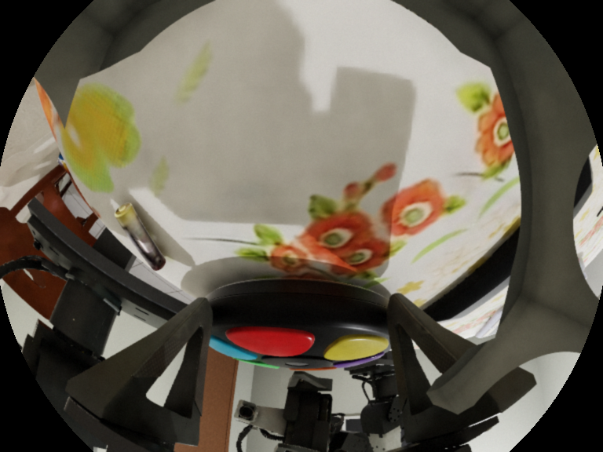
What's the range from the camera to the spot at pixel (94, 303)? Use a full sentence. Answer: Relative to the camera, the spot at pixel (94, 303) sits at a depth of 10.8cm.
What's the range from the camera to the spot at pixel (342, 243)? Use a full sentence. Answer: Relative to the camera, the spot at pixel (342, 243) sits at a depth of 8.9cm.
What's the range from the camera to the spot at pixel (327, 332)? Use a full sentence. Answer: Relative to the camera, the spot at pixel (327, 332) sits at a depth of 9.5cm.
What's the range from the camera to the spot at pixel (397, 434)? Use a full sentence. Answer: Relative to the camera, the spot at pixel (397, 434) sits at a depth of 25.0cm.
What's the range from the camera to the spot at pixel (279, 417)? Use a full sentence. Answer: Relative to the camera, the spot at pixel (279, 417) sits at a depth of 22.7cm.
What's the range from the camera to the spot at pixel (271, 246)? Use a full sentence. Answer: Relative to the camera, the spot at pixel (271, 246) sits at a depth of 9.3cm.
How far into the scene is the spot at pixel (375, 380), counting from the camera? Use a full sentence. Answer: Seen from the camera, the spot at pixel (375, 380) lies at a depth of 35.8cm.
